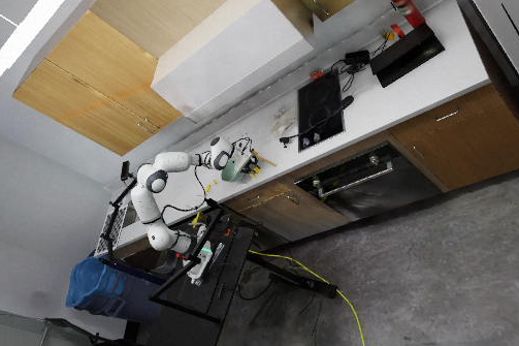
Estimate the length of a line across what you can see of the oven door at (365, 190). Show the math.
Real size ≈ 60.0 cm
Edge pixels: (325, 204), (420, 172)
Size in pixels = √((420 - 325)² + (204 - 172)²) = 100 px
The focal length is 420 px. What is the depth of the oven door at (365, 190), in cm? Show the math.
Distance from the camera = focal length × real size / size in pixels = 420 × 60.0 / 100 = 252.0 cm
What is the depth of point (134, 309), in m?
3.646
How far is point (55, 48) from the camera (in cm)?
216.1
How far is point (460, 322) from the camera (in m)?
2.174
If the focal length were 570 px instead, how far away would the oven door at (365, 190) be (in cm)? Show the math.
Distance from the camera = focal length × real size / size in pixels = 570 × 60.0 / 100 = 342.0 cm
